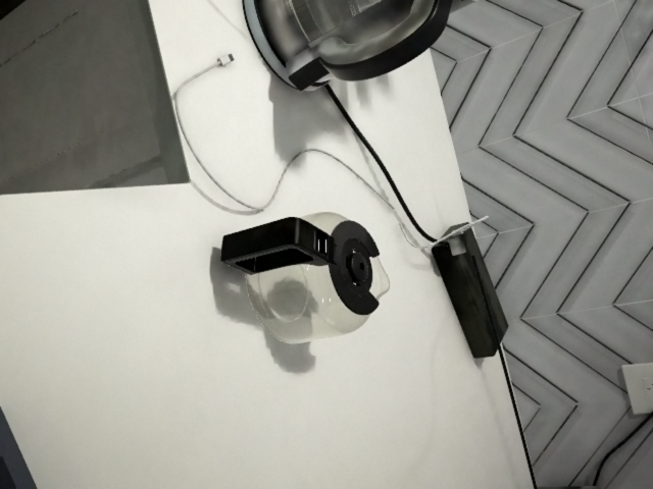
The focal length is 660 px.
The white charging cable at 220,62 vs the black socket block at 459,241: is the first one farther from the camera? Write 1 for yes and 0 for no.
0
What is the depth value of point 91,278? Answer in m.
Estimated at 0.508 m.
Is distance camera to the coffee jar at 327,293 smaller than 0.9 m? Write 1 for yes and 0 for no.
1
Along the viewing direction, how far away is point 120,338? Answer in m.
The camera is 0.518 m from point 120,338.
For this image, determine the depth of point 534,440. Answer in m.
Close to 1.114 m.
